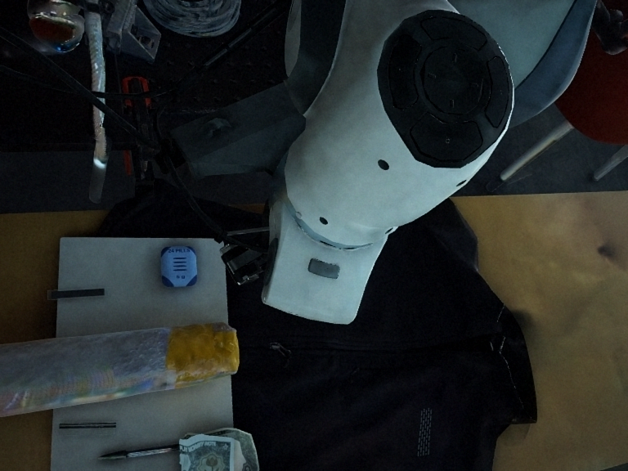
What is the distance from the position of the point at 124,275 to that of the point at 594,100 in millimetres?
1285

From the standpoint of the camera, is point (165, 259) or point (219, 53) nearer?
point (219, 53)

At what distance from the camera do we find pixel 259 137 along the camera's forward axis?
0.402 metres

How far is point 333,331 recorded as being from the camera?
75.5 cm

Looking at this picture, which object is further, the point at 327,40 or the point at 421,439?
the point at 421,439

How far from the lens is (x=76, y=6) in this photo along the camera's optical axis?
63.7 cm

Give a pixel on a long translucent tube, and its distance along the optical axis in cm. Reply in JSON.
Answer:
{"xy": [54, 370], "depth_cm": 57.9}

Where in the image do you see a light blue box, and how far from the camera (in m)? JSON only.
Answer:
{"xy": [183, 270], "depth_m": 0.693}

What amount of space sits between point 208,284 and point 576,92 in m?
1.213

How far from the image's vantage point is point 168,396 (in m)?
0.661

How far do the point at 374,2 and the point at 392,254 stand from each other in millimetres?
575

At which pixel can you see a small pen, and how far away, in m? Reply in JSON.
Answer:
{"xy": [135, 453], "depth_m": 0.623}

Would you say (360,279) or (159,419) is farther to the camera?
(159,419)

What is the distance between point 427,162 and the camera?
0.822 ft

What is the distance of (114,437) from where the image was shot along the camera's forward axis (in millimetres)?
629

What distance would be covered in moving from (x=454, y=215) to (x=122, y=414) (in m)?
0.563

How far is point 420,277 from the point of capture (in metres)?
0.832

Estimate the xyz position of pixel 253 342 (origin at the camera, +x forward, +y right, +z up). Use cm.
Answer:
(72.3, -7.9, -13.8)

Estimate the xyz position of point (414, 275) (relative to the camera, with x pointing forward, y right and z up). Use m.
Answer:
(0.830, 0.150, -0.060)

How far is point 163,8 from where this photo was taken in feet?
2.284
